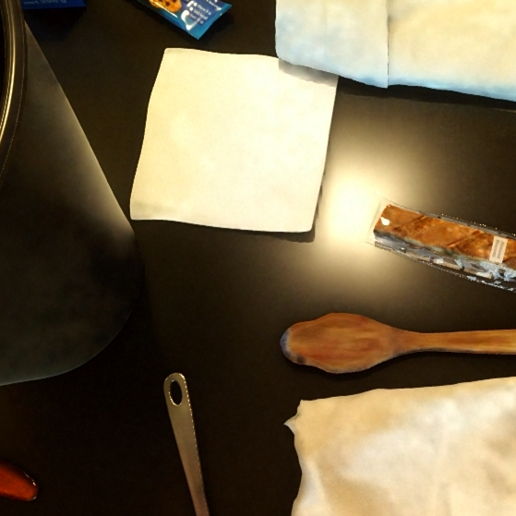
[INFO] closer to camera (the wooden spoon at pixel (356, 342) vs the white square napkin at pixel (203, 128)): wooden spoon
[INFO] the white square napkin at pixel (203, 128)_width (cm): 16.3
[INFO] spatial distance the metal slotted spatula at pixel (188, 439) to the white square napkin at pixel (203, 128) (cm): 26.1
